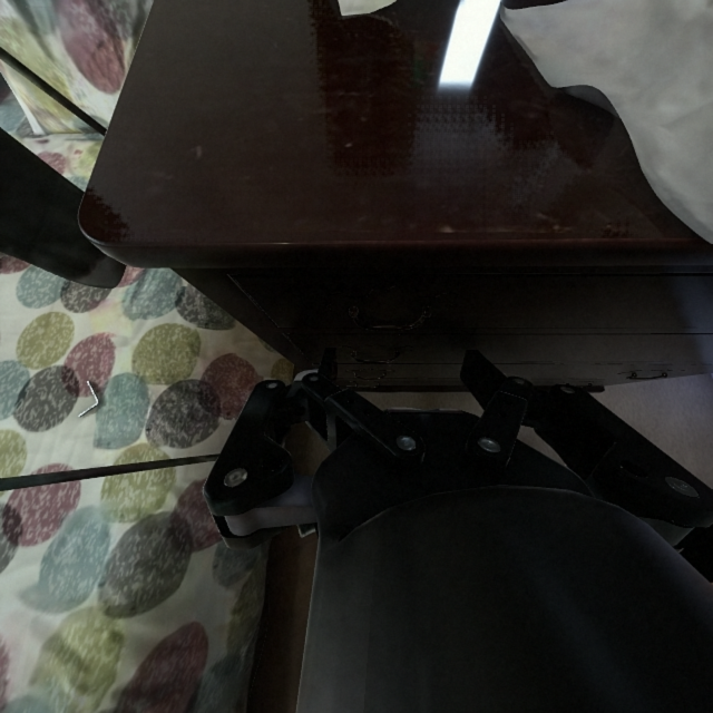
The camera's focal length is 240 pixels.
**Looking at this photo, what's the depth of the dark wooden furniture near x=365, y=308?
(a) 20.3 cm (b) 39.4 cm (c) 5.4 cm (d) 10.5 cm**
a

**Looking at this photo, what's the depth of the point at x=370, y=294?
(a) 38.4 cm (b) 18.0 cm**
b

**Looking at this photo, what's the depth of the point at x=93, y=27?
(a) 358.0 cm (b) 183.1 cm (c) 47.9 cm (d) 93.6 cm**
c

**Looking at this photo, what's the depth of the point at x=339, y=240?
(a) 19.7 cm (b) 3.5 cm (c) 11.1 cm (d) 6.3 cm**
c

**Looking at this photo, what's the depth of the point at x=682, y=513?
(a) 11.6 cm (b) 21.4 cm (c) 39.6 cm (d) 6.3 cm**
d

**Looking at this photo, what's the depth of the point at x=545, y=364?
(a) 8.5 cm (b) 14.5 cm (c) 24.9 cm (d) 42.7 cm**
d

